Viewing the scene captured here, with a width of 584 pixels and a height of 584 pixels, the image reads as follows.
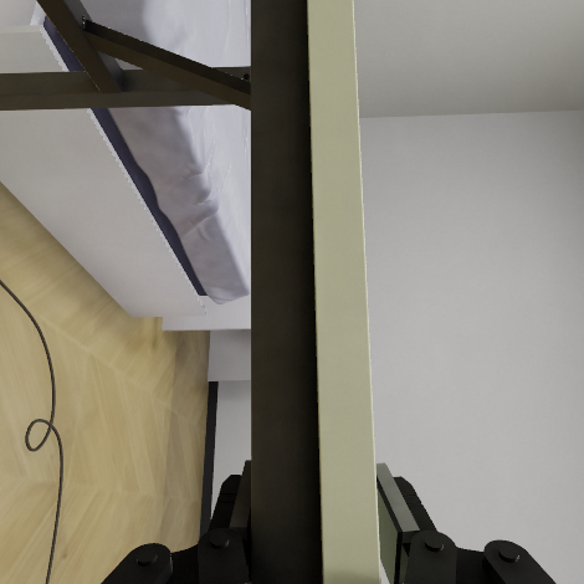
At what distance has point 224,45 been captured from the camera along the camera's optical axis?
1.538 meters

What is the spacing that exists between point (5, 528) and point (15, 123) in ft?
2.932

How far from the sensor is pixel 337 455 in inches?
4.99

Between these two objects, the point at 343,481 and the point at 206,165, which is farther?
the point at 206,165

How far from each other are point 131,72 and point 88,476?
1345 millimetres

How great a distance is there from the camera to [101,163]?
3.742 feet

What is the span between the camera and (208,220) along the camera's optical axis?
4.664 feet

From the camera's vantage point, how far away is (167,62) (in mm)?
477

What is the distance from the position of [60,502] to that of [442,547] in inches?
58.91

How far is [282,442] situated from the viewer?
0.465ft

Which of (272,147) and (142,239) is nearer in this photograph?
(272,147)

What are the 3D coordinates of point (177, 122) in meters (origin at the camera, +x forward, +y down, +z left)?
(1.091, -0.357, 0.242)

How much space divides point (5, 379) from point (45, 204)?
17.32 inches

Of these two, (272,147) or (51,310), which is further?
(51,310)

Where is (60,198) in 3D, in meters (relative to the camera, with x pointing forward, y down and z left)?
(1.259, -0.227, 0.567)

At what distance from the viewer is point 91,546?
1.535m

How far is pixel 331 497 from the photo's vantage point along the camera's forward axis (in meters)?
0.124
